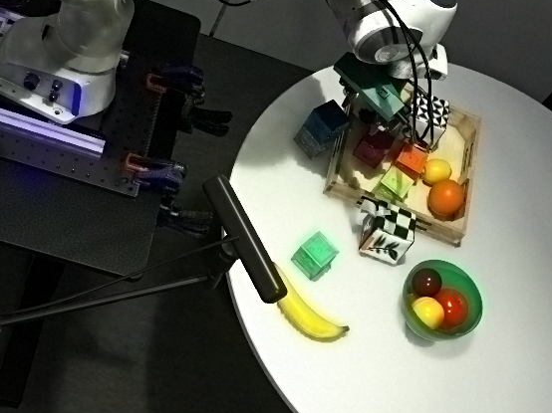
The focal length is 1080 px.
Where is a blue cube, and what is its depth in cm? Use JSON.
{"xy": [324, 117], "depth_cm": 201.3}
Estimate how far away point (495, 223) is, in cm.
217.5
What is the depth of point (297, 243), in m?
1.97
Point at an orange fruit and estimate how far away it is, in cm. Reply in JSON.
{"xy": [439, 198], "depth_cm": 207.9}
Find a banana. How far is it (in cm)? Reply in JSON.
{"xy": [303, 321], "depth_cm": 186.1}
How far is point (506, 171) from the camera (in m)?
2.26
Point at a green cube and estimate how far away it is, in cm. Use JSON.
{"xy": [312, 261], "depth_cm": 191.4}
